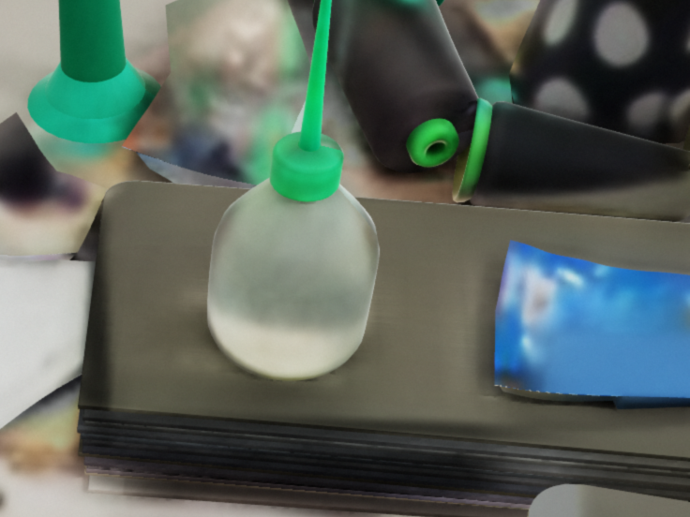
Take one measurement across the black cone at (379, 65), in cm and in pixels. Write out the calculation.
True span ≈ 6.1 cm
Edge pixels: (339, 84), (448, 34)
Apparent span = sqrt((448 - 339)^2 + (84 - 34)^2) = 120 px
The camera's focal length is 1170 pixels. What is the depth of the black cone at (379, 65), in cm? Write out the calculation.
Depth = focal length * true span / apparent span = 1170 * 6.1 / 120 = 59.5 cm
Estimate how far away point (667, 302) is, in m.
0.490
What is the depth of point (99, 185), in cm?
57.6
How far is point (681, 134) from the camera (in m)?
0.591
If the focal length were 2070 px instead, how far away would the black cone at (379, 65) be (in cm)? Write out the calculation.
Depth = focal length * true span / apparent span = 2070 * 6.1 / 120 = 105.2 cm
